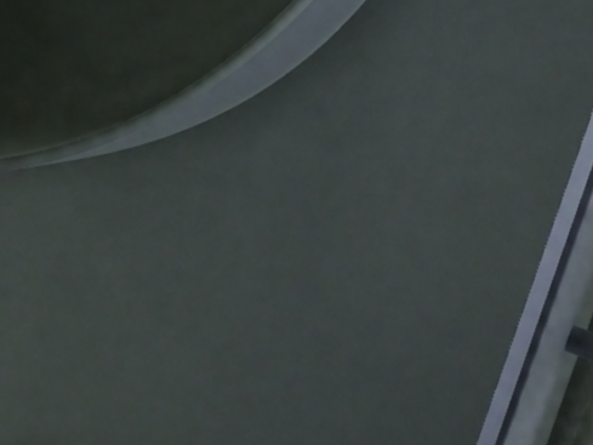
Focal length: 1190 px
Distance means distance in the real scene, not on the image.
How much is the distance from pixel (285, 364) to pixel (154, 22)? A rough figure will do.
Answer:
Best guess: 8 centimeters.
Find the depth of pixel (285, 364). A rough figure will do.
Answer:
Its depth is about 24 centimeters.
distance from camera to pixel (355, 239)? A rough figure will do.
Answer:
The depth is 24 centimeters.
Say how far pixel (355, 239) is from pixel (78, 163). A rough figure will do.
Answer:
Looks like 6 centimeters.
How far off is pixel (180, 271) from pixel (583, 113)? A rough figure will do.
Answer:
Straight line: 9 centimeters.
